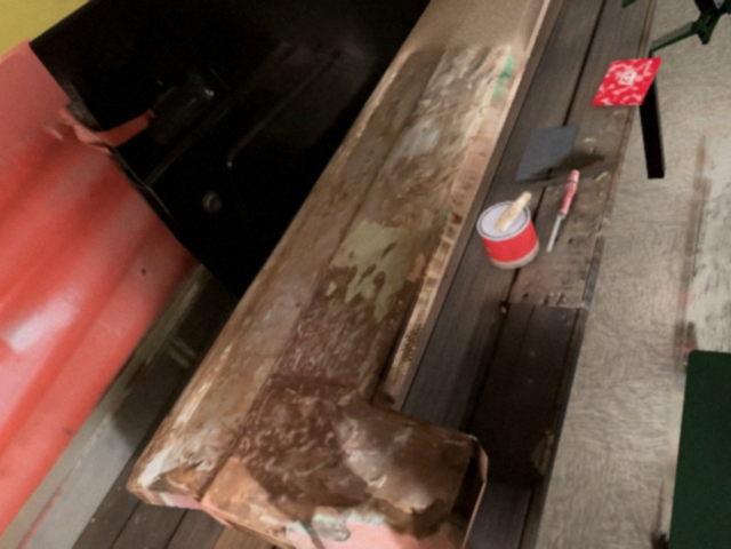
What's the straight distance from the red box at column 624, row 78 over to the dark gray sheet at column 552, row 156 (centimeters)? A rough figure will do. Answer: approximately 22cm
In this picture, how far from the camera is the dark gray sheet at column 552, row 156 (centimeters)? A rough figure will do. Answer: approximately 100cm
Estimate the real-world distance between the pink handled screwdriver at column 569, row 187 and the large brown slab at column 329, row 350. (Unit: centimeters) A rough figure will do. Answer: approximately 49cm
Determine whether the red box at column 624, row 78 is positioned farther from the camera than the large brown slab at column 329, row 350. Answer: yep
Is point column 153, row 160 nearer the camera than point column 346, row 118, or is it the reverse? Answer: point column 153, row 160
